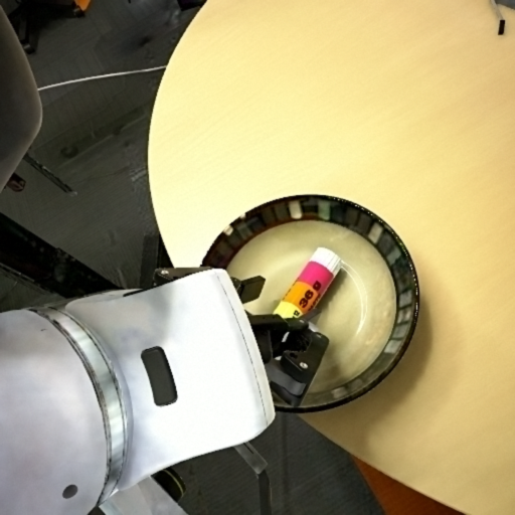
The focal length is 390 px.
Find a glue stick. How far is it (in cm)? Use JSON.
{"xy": [317, 265], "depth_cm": 36.6}
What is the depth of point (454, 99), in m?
0.463
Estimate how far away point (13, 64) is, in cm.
10.6
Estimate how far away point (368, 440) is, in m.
0.331
